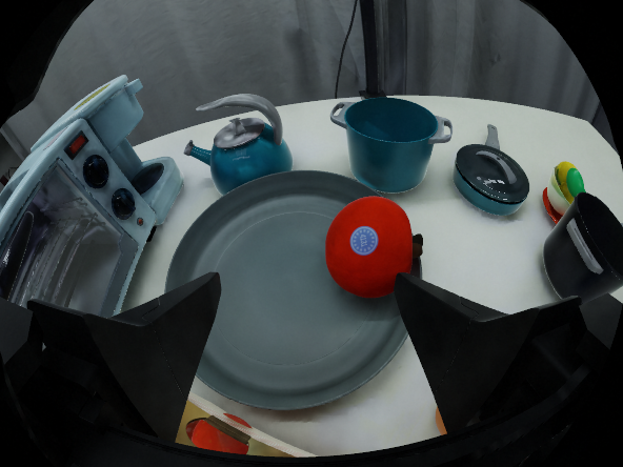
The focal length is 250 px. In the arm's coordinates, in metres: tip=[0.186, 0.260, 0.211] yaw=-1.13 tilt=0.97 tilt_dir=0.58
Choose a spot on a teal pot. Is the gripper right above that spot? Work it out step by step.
Teal pot: pixel (405, 136)
Where the gripper would land: (329, 338)
Offset right in the image ≈ 0.130 m
Offset up in the image ≈ 0.257 m
Image right, in the arm's axes = (cos(yaw), sin(yaw)) = (cos(-1.13), sin(-1.13)) = (0.427, -0.904)
Image up, in the arm's axes = (-sin(yaw), cos(yaw)) = (0.904, 0.427)
Move = offset right × image right + offset up × image up = 0.130 × (0.427, -0.904) + 0.257 × (0.904, 0.427) = (0.288, -0.008) m
Goal = tip + move = (0.186, 0.260) + (0.288, -0.008) = (0.474, 0.252) m
Length of the move = √(0.288² + (-0.008)²) = 0.288 m
Lined up (within 0.02 m)? 0.288 ≥ 0.02, so no
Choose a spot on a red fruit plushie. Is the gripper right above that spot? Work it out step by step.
Red fruit plushie: pixel (369, 228)
Where the gripper would land: (329, 338)
Offset right in the image ≈ 0.039 m
Offset up in the image ≈ 0.059 m
Image right, in the arm's axes = (cos(yaw), sin(yaw)) = (cos(-1.13), sin(-1.13)) = (0.427, -0.904)
Image up, in the arm's axes = (-sin(yaw), cos(yaw)) = (0.904, 0.427)
Move = offset right × image right + offset up × image up = 0.039 × (0.427, -0.904) + 0.059 × (0.904, 0.427) = (0.070, -0.010) m
Goal = tip + move = (0.186, 0.260) + (0.070, -0.010) = (0.256, 0.250) m
Length of the move = √(0.070² + (-0.010)²) = 0.071 m
Lined up (within 0.02 m)? 0.071 ≥ 0.02, so no
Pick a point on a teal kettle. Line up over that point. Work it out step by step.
Teal kettle: pixel (225, 173)
Where the gripper would land: (329, 338)
Offset right in the image ≈ -0.113 m
Offset up in the image ≈ 0.192 m
Image right, in the arm's axes = (cos(yaw), sin(yaw)) = (cos(-1.13), sin(-1.13)) = (0.427, -0.904)
Image up, in the arm's axes = (-sin(yaw), cos(yaw)) = (0.904, 0.427)
Move = offset right × image right + offset up × image up = -0.113 × (0.427, -0.904) + 0.192 × (0.904, 0.427) = (0.125, 0.184) m
Goal = tip + move = (0.186, 0.260) + (0.125, 0.184) = (0.311, 0.444) m
Length of the move = √(0.125² + 0.184²) = 0.222 m
Lined up to begin with (within 0.02 m)? 0.222 ≥ 0.02, so no
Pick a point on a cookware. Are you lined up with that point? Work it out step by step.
Cookware: pixel (484, 174)
Where the gripper would land: (329, 338)
Offset right in the image ≈ 0.208 m
Offset up in the image ≈ 0.157 m
Image right, in the arm's axes = (cos(yaw), sin(yaw)) = (cos(-1.13), sin(-1.13)) = (0.427, -0.904)
Image up, in the arm's axes = (-sin(yaw), cos(yaw)) = (0.904, 0.427)
Move = offset right × image right + offset up × image up = 0.208 × (0.427, -0.904) + 0.157 × (0.904, 0.427) = (0.231, -0.121) m
Goal = tip + move = (0.186, 0.260) + (0.231, -0.121) = (0.417, 0.139) m
Length of the move = √(0.231² + (-0.121)²) = 0.261 m
Lined up (within 0.02 m)? 0.261 ≥ 0.02, so no
